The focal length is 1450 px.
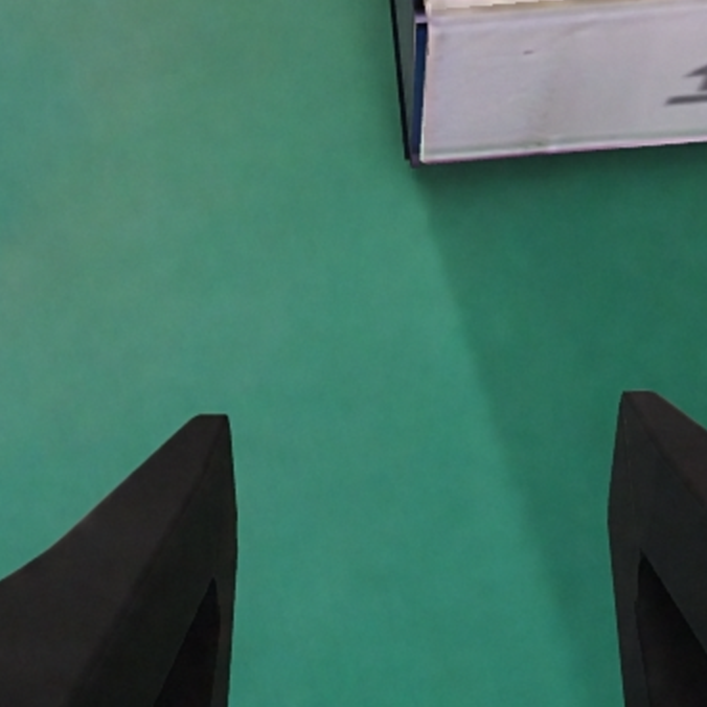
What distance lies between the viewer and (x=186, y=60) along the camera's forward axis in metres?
0.26

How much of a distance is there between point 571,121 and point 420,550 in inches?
2.99

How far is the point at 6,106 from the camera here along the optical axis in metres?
0.26

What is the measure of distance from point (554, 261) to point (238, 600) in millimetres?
80

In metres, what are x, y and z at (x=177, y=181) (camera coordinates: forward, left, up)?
(0.257, 0.031, 0.030)

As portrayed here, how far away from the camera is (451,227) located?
0.834ft

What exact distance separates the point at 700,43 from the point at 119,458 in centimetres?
11.6

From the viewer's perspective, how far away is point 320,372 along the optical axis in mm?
249

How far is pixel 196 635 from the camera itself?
0.377ft

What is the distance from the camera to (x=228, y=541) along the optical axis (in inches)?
4.84

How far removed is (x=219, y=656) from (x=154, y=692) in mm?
25

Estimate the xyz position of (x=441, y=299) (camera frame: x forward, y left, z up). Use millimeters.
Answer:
(251, -15, 9)

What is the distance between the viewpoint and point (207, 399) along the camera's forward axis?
0.814ft

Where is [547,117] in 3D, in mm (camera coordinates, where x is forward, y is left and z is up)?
(239, -32, 39)

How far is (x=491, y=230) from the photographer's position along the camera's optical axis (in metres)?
0.25

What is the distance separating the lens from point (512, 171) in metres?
0.26
